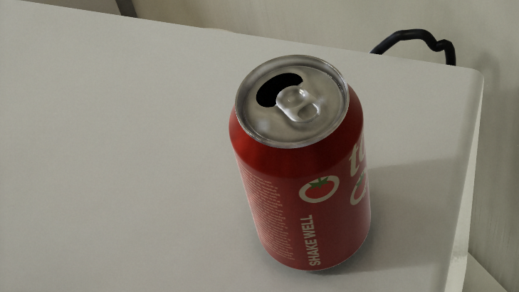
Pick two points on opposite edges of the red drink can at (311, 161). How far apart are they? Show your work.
Real size: about 6.3 cm
Endpoints: (238, 167), (366, 157)
Apparent size = sqrt((366 - 238)^2 + (167 - 157)^2) = 128 px
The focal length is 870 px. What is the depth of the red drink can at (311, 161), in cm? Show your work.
Distance from the camera = focal length * real size / apparent size = 870 * 6.3 / 128 = 42.8 cm
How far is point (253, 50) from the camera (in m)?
0.587
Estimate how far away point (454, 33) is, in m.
0.633
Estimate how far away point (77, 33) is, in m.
0.602
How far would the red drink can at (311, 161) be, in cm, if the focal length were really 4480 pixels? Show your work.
Distance from the camera = focal length * real size / apparent size = 4480 * 6.3 / 128 = 220.5 cm
